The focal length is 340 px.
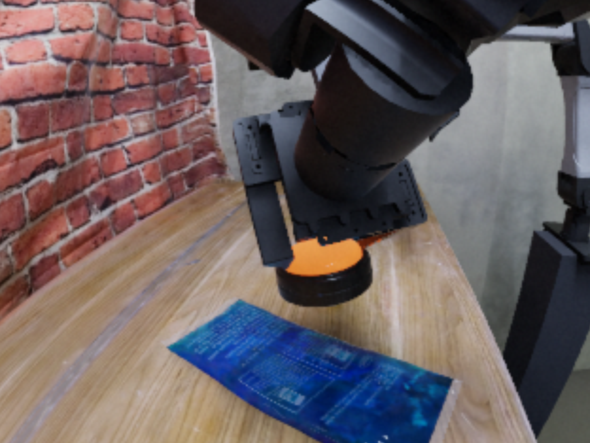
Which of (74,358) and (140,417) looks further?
(74,358)

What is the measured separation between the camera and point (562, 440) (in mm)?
808

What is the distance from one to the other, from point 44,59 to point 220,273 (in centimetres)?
51.9

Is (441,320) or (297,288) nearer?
(297,288)

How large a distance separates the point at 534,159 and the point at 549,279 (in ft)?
1.994

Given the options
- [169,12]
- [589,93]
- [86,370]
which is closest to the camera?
[86,370]

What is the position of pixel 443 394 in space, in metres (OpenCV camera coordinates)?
(0.124, 0.150, 0.248)

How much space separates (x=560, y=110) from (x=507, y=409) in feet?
3.639

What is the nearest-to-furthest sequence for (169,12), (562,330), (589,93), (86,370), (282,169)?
1. (282,169)
2. (86,370)
3. (589,93)
4. (562,330)
5. (169,12)

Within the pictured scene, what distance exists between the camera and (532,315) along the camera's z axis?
592mm

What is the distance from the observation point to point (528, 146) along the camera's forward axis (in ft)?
3.068

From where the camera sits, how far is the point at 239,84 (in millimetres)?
1107

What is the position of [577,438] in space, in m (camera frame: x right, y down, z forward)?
(1.059, 0.837, 0.786)

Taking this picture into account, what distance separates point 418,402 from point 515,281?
111.1cm

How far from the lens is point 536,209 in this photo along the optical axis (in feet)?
3.234

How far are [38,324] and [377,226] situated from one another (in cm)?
50.7

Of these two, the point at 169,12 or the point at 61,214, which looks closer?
the point at 61,214

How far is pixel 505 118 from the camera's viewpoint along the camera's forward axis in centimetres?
93.1

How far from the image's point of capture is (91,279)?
21.14 inches

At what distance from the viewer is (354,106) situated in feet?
0.395

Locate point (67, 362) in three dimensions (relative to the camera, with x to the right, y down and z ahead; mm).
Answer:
(-285, 154, 327)

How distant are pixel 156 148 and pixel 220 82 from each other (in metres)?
0.347

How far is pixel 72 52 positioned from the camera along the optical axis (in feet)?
1.750
